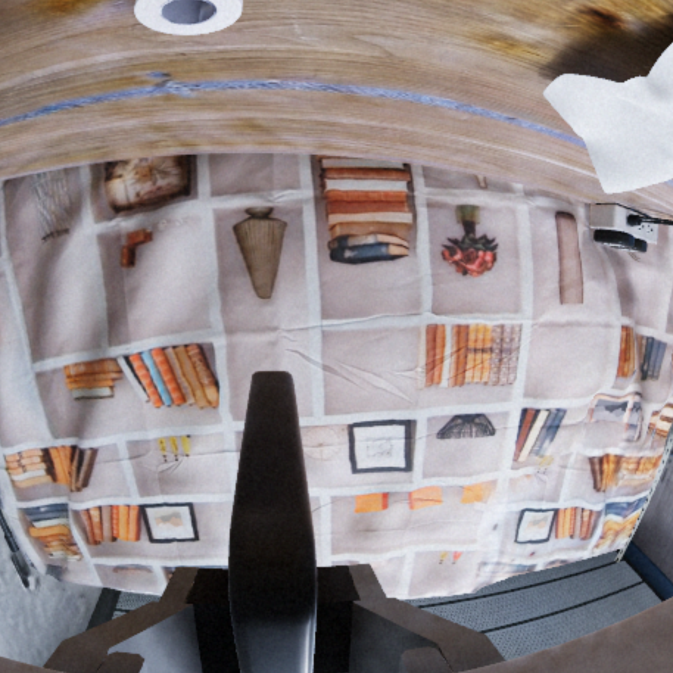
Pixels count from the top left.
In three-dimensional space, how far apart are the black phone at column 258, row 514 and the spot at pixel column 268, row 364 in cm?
59.7cm.
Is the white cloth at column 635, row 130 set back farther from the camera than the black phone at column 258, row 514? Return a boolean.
True
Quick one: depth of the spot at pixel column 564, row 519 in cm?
79.7cm.
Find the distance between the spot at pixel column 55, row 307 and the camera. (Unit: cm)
57.4cm.
